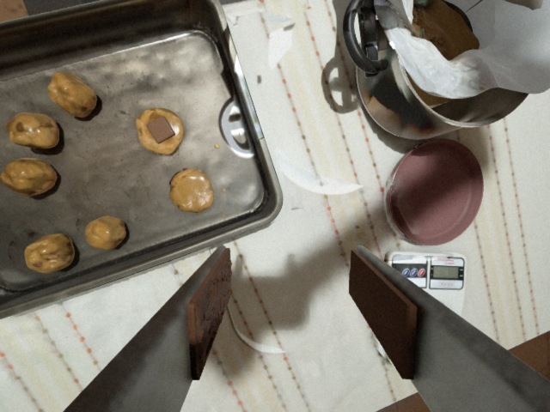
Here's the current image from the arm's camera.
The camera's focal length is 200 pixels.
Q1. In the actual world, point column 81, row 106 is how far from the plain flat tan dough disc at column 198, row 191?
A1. 0.168 meters.

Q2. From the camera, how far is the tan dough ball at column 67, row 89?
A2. 0.234 meters.

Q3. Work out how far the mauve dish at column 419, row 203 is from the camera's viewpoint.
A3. 0.361 meters.

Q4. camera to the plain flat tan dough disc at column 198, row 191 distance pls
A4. 0.296 meters.

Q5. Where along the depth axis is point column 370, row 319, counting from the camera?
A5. 0.083 meters.

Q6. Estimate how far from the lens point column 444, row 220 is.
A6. 0.373 meters.

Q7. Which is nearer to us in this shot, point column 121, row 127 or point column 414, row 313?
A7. Point column 414, row 313.

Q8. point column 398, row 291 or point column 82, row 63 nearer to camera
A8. Point column 398, row 291.

